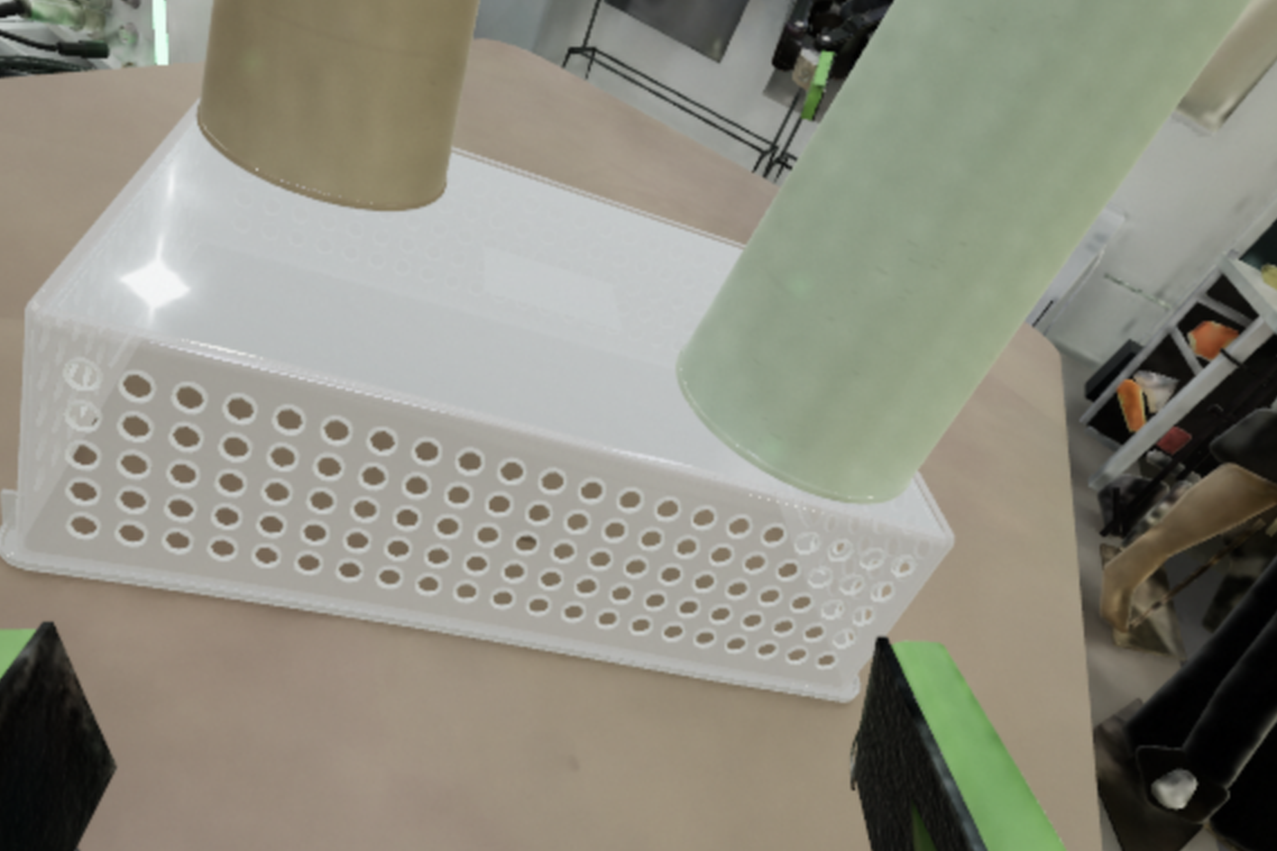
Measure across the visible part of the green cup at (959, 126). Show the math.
Actual size ~ 7.1 cm
Opposite edges: (860, 56), (1094, 222)
Size in the image = sqrt((1094 - 860)**2 + (222 - 56)**2) = 287 px
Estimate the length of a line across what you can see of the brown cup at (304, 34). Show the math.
Actual size ~ 7.9 cm
Opposite edges: (211, 22), (468, 57)
Size in the image = sqrt((468 - 211)**2 + (57 - 22)**2) = 259 px
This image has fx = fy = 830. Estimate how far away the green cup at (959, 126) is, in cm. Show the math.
Depth = focal length * actual size / size in the image = 830 * 7.1 / 287 = 20.5 cm
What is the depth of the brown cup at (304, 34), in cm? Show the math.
Depth = focal length * actual size / size in the image = 830 * 7.9 / 259 = 25.3 cm
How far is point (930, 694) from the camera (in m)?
0.08
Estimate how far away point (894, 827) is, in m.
0.08
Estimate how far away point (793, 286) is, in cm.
22.6
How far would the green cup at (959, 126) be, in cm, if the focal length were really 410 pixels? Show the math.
Depth = focal length * actual size / size in the image = 410 * 7.1 / 287 = 10.1 cm
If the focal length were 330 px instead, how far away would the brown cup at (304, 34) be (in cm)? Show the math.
Depth = focal length * actual size / size in the image = 330 * 7.9 / 259 = 10.1 cm
